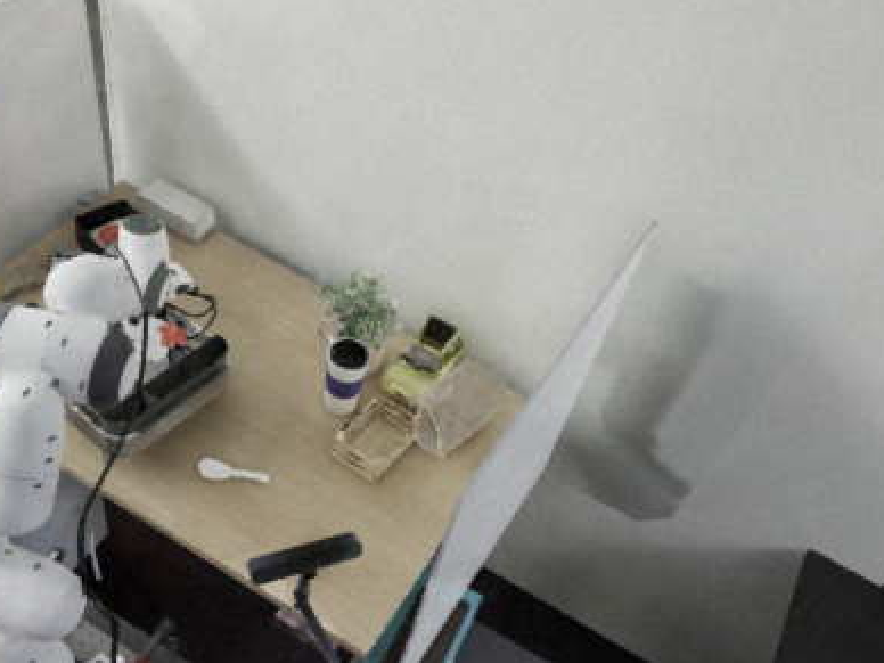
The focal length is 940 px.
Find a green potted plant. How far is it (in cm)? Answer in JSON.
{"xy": [356, 329], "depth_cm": 195.8}
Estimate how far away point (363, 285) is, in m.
2.031
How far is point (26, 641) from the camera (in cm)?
129.7
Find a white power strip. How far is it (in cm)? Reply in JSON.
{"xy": [187, 217], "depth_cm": 223.2}
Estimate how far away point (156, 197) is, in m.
2.259
